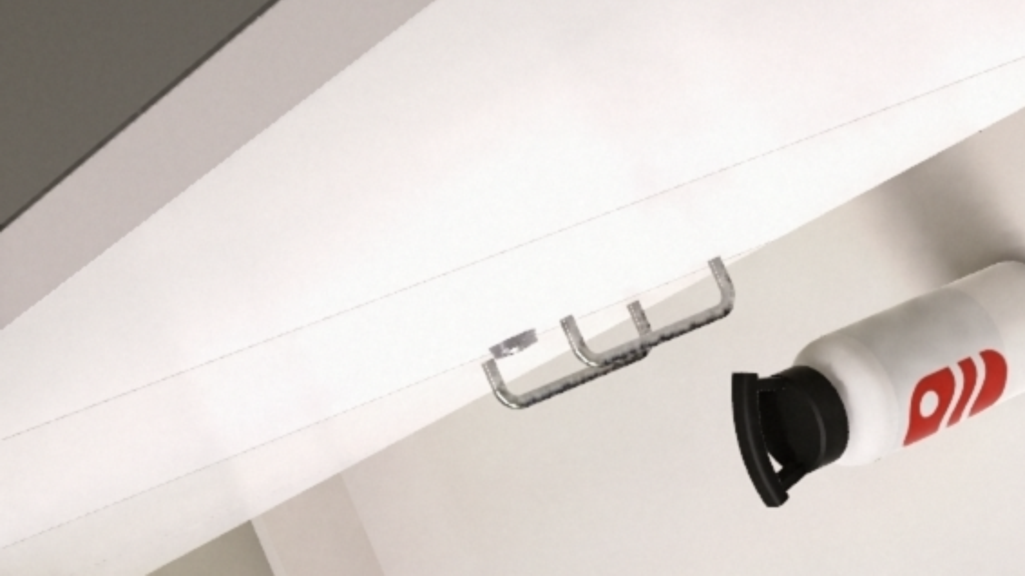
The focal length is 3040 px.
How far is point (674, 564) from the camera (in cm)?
258.6
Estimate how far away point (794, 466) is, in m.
2.036
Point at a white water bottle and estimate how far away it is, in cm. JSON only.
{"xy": [1013, 348], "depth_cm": 211.0}
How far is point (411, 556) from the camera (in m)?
2.903
